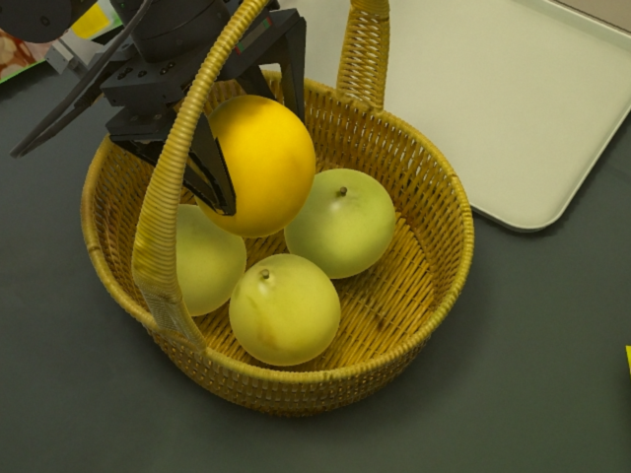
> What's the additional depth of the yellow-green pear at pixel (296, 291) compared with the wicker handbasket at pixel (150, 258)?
12.8cm, approximately.
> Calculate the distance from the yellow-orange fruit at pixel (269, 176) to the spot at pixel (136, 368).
They're about 19.0cm apart.
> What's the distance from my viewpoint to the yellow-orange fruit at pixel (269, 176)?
Roughly 59.2cm from the viewpoint.
